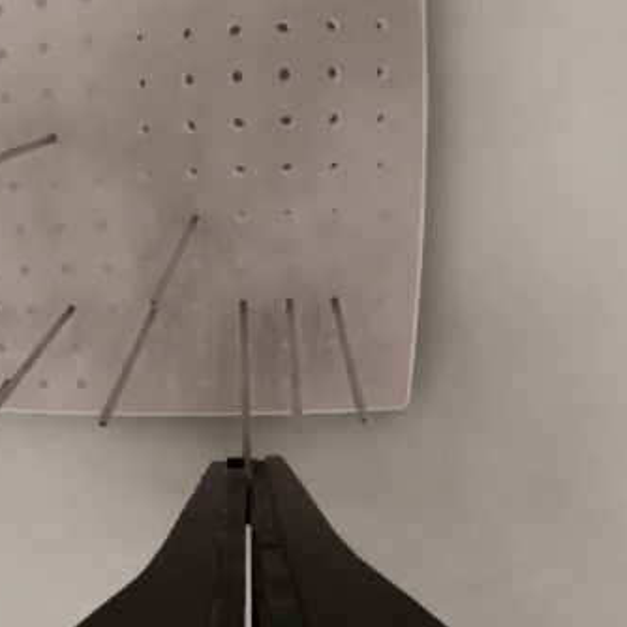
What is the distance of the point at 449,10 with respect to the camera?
12.2 centimetres

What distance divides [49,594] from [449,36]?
0.687 ft

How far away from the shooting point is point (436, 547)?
182mm

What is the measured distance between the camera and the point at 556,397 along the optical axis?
163mm

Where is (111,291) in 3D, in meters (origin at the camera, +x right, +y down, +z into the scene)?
(-0.044, -0.005, 0.129)

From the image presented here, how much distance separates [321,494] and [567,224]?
0.099 meters

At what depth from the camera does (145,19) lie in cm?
10.7

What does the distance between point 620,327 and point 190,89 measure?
0.419 ft

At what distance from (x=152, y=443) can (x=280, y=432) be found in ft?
0.115

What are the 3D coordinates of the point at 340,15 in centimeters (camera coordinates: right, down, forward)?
(0.7, -5.8, 11.0)

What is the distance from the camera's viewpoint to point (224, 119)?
11.6 centimetres

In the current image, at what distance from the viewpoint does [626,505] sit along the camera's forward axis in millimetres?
183

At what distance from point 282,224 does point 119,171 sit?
0.118 ft

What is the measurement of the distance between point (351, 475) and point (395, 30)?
0.116 metres

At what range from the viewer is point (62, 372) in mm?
136

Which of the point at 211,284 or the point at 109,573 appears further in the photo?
the point at 109,573

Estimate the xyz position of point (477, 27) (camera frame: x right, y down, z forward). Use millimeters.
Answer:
(39, -63, 124)

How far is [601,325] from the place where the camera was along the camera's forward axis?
6.12 inches

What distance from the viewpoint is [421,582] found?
0.188m
